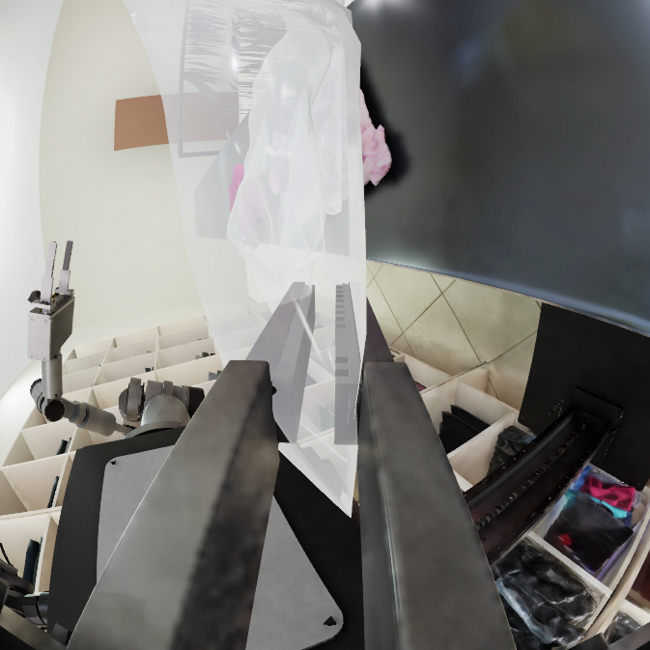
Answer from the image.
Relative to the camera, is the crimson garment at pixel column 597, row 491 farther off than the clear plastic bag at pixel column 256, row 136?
Yep

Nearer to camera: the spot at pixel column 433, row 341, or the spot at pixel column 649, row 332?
The spot at pixel column 649, row 332

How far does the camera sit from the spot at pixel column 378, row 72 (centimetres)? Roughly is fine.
Approx. 25 cm

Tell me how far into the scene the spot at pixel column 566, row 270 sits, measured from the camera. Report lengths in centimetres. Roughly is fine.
Approx. 15 cm

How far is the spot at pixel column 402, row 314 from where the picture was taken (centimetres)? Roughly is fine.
Approx. 189 cm

